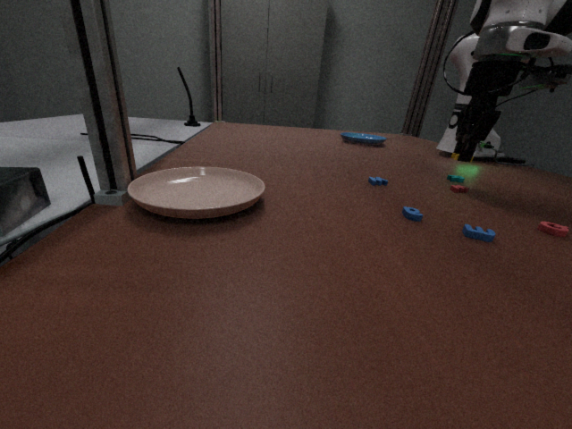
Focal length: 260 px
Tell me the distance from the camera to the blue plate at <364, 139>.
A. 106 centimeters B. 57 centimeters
A. 106 centimeters

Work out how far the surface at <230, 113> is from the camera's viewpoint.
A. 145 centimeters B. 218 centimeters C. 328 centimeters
B. 218 centimeters

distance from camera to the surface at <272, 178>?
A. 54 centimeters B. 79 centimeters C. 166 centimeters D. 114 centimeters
A. 54 centimeters

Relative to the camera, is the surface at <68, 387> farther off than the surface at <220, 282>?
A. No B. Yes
A. No

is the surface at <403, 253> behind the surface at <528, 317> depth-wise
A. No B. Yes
B. Yes

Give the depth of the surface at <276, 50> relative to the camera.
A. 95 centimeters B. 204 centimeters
B. 204 centimeters

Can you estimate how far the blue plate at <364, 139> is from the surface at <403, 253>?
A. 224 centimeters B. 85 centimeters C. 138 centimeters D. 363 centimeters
B. 85 centimeters

